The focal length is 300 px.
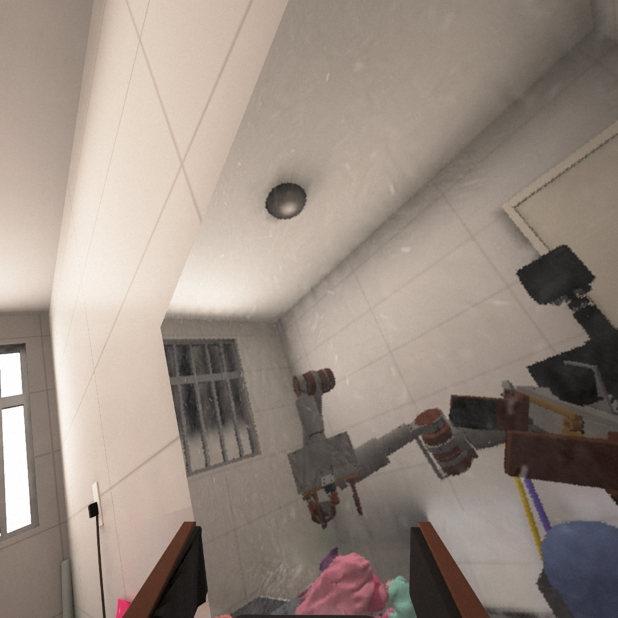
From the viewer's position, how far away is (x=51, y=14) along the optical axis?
0.761 m

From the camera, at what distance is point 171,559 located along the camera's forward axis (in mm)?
90

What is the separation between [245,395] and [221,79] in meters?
0.349

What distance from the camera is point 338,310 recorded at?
0.693 feet

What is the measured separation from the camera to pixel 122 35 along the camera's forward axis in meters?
0.600

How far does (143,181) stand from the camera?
52.7cm

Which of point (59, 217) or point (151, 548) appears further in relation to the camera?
point (59, 217)

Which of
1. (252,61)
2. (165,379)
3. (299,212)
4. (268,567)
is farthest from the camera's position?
(165,379)

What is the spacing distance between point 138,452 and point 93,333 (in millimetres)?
448

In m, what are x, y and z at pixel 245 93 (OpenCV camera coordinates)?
(-0.065, -0.220, 0.304)

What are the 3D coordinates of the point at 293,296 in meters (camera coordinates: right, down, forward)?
(-0.013, -0.011, 0.247)

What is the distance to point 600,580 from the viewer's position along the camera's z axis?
0.375ft

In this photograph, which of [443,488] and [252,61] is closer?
[443,488]

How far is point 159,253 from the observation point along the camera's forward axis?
483 mm

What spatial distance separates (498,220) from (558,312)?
0.048 meters

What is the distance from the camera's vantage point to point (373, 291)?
7.48 inches

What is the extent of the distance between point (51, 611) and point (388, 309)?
6.375ft
